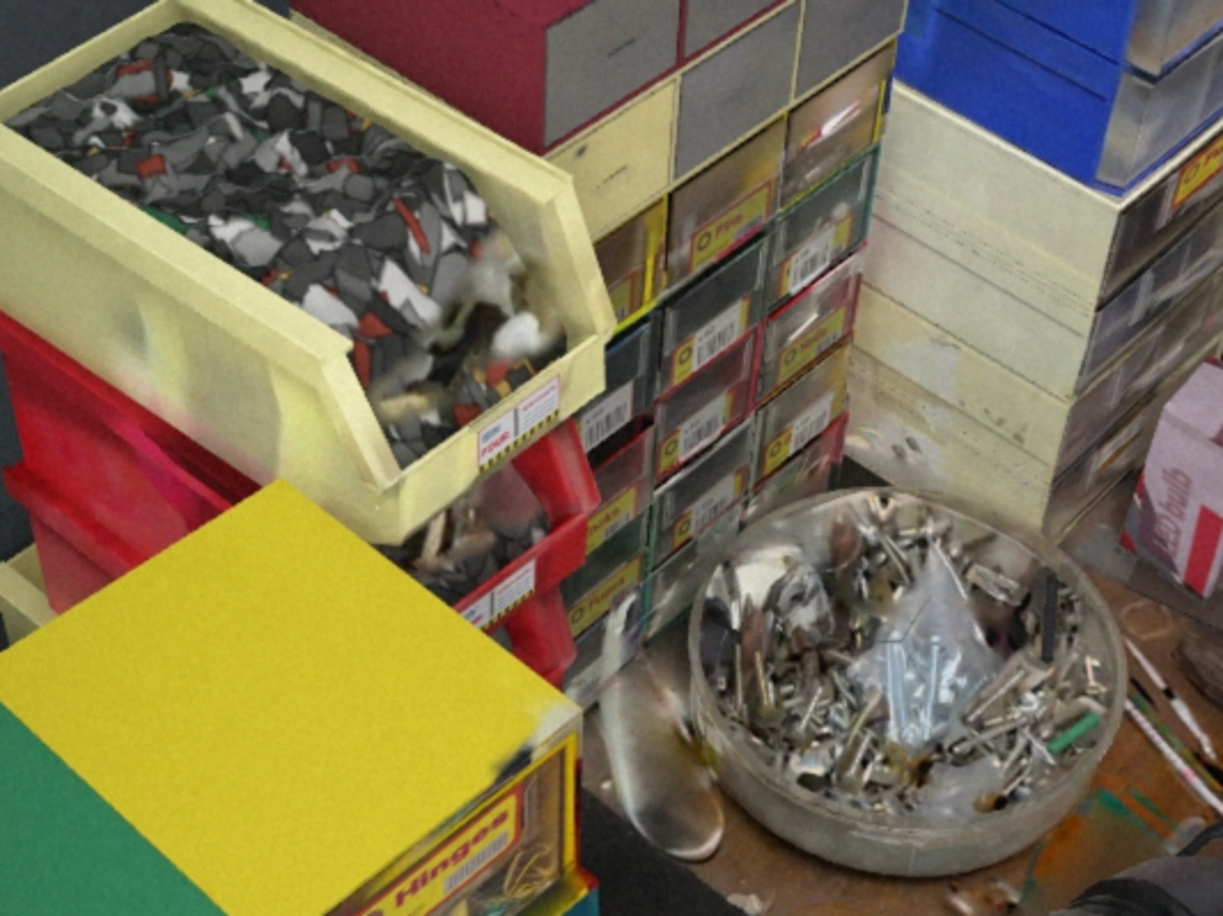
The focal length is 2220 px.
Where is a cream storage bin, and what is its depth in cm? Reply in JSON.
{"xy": [134, 290], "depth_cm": 80.1}
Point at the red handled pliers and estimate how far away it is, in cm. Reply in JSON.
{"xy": [1221, 671], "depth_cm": 113.6}
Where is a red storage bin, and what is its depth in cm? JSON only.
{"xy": [90, 444], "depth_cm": 89.7}
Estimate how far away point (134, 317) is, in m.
0.813
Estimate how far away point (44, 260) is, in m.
0.834
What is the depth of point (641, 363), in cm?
98.1
